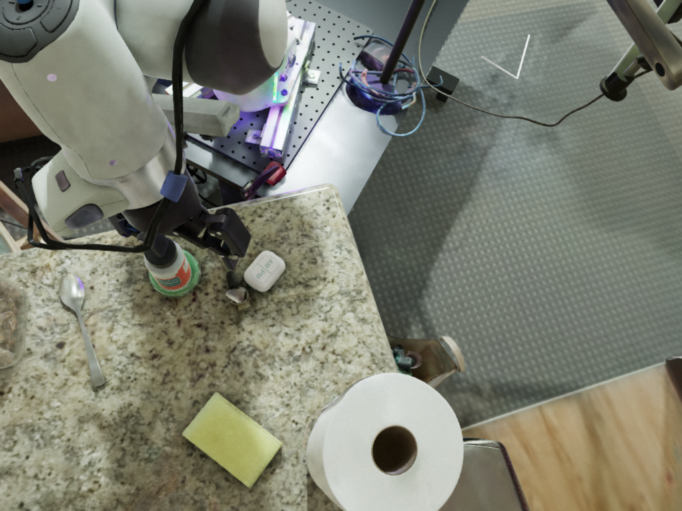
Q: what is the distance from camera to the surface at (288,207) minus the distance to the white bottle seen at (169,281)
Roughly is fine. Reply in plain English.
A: Looks like 0.13 m.
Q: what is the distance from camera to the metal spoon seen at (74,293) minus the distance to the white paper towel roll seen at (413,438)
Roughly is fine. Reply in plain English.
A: Looks like 0.27 m.
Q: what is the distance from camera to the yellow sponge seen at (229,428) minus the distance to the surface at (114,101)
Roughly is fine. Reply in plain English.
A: Looks like 0.34 m.
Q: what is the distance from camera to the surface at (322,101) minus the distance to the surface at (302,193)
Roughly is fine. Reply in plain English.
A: Looks like 0.32 m.
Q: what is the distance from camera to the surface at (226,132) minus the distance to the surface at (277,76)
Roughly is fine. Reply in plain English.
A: Looks like -0.51 m.
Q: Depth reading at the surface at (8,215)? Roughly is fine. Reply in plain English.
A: It's 1.81 m away.
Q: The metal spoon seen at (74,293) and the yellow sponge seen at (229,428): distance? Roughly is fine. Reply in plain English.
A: approx 0.29 m
